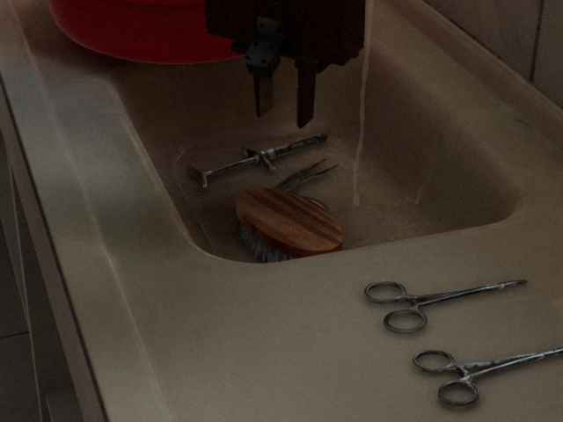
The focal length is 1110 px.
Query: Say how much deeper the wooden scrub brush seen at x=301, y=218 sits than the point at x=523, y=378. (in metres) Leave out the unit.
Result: 0.295
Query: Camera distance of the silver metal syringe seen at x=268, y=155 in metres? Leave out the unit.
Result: 1.214
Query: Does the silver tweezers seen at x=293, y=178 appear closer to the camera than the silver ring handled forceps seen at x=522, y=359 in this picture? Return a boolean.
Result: False
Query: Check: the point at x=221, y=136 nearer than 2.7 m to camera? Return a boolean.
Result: True
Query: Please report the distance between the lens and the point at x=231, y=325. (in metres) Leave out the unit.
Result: 0.800
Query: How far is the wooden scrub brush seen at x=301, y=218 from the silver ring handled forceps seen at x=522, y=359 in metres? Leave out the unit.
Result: 0.335
